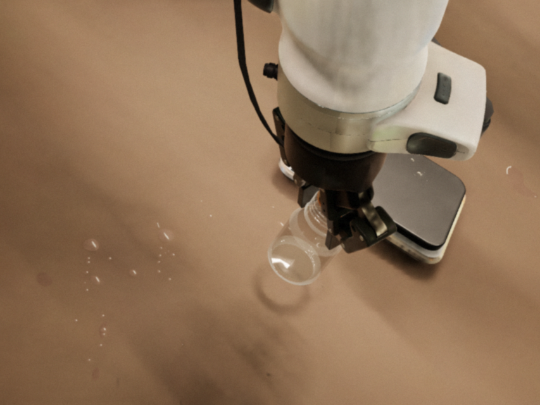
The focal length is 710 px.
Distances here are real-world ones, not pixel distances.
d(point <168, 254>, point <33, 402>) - 7 in
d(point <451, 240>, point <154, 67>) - 16 in
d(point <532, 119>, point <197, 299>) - 26 in
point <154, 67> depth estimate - 33 in
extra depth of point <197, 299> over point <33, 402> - 4 in
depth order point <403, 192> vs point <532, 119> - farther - Point <532, 119>
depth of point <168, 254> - 26 in
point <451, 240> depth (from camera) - 32 in
